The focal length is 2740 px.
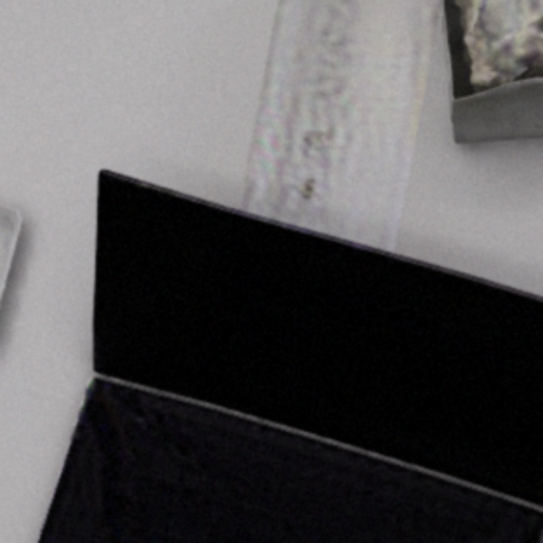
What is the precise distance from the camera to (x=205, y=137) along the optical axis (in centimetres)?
205.4

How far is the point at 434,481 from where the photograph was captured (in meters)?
1.98

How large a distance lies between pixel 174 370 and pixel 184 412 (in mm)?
36

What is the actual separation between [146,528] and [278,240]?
275mm

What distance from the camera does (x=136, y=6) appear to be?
207.9cm

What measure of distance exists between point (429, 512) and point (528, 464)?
8.4cm

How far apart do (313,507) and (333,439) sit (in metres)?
0.05

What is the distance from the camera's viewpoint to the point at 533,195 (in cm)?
202.5

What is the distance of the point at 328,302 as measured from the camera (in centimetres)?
187.1

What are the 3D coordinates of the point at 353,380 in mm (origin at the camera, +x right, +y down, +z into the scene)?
(57, 77, 1931)

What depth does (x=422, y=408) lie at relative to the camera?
75.98 inches

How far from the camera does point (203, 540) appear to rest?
198.5cm

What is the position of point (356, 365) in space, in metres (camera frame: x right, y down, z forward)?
(0.059, 0.065, 1.915)

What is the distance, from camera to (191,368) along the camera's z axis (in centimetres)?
198.0
